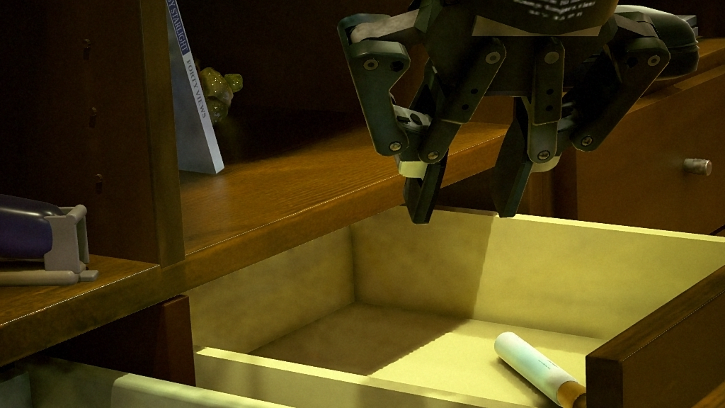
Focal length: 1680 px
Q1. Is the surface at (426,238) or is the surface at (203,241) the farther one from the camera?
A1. surface at (426,238)

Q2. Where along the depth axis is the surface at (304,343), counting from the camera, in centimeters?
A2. 105.2

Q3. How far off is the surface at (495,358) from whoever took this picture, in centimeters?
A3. 100.7

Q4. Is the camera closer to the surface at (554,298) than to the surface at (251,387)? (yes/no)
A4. no

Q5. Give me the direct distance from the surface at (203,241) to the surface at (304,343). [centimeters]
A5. 24.6

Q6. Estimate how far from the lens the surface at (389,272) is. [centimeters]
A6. 111.2

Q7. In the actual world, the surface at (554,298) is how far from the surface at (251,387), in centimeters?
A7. 29.3

